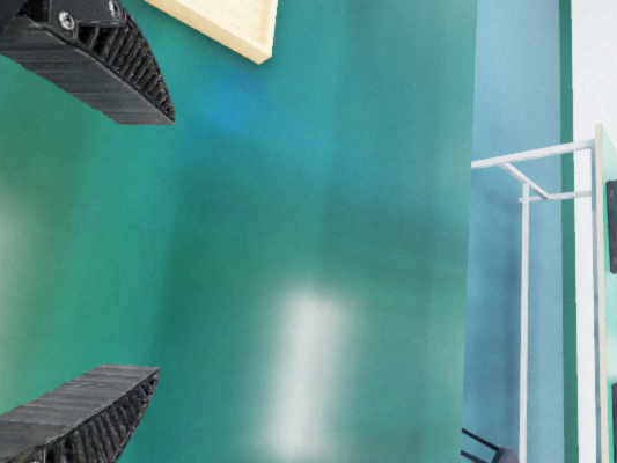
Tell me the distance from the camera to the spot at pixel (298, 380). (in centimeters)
47.5 centimetres
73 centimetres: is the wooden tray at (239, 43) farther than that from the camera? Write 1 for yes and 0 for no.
0
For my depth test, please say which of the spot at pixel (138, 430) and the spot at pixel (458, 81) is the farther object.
the spot at pixel (458, 81)
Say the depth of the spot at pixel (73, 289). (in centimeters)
32.3 centimetres
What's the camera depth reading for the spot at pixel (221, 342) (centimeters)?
40.9 centimetres
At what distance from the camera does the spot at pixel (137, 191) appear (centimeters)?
36.0 centimetres
